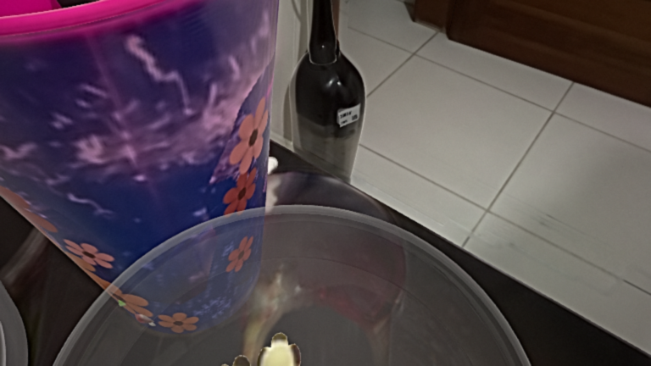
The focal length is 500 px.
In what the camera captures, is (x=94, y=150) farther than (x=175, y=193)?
No

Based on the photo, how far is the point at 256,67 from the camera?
11.3cm

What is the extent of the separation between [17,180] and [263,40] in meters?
0.06

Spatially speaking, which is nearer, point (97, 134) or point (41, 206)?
point (97, 134)

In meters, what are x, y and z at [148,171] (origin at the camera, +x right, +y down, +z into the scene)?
(-0.038, -0.002, 0.108)

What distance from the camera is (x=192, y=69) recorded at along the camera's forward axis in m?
0.09

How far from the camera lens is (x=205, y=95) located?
101 mm

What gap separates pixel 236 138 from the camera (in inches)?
4.77

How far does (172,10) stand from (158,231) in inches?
2.54

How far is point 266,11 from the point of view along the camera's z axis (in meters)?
0.11

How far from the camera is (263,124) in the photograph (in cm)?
13.4

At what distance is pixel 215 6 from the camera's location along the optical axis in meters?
0.09

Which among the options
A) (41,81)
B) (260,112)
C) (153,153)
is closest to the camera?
(41,81)

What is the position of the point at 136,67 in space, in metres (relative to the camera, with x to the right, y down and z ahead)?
(-0.032, -0.020, 0.085)

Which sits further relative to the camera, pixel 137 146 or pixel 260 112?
pixel 260 112

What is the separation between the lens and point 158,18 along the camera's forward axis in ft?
0.27

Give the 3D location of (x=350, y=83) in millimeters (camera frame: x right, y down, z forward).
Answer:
(44, -175, 878)

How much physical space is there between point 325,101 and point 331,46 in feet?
0.31

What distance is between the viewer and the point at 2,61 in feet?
0.25

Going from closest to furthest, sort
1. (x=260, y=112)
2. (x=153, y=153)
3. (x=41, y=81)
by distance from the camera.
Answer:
(x=41, y=81) → (x=153, y=153) → (x=260, y=112)

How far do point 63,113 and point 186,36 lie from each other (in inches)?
1.00

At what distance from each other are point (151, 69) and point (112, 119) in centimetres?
1.3

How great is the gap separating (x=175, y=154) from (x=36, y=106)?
0.096 feet
